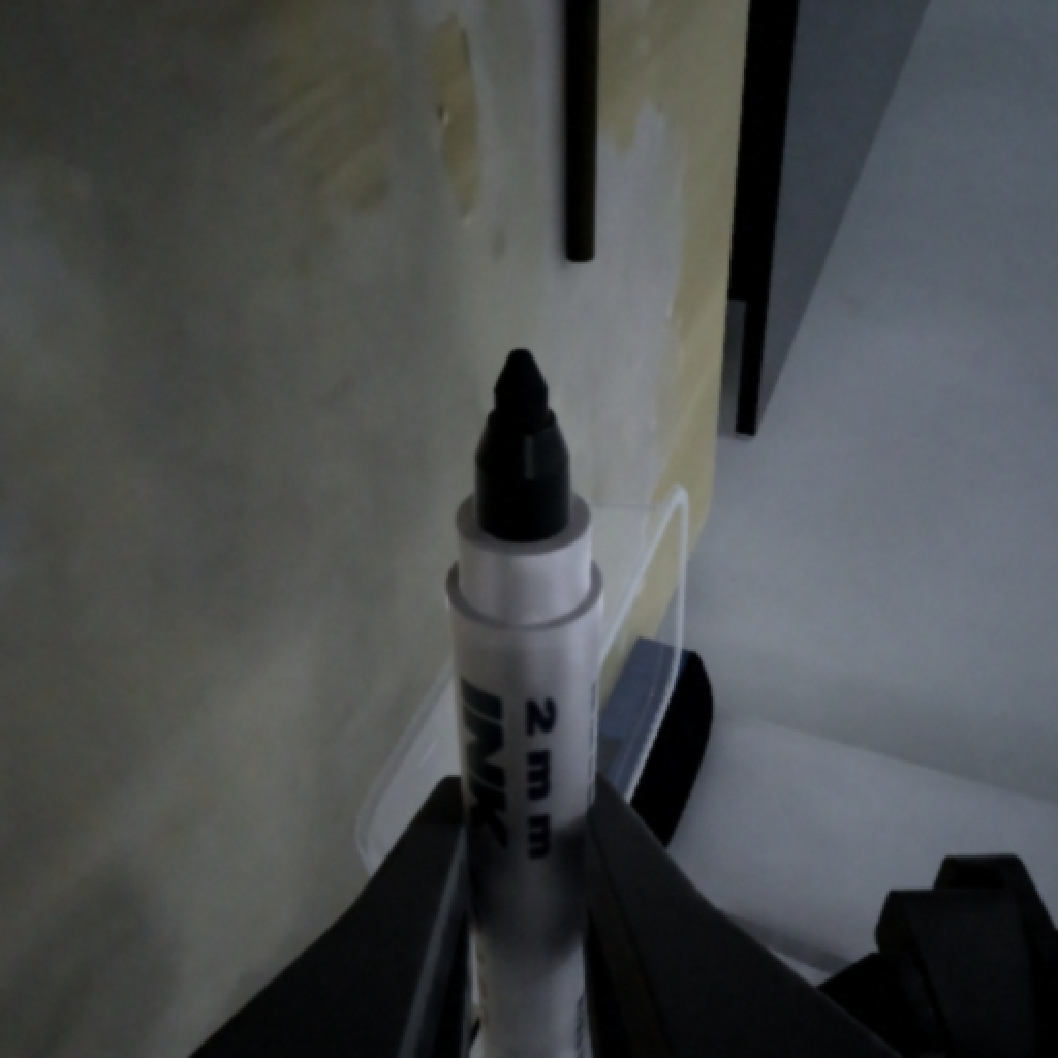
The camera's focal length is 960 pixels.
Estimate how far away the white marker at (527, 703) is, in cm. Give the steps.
Real span ≈ 1.4 cm
Edge pixels: (454, 703), (598, 703)
Span in the image = 598 − 454 = 144 px
Distance = focal length × real span / span in the image = 960 × 1.4 / 144 = 9.3 cm
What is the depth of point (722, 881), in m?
0.481
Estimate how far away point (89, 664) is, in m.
0.158
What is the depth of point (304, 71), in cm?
17.4
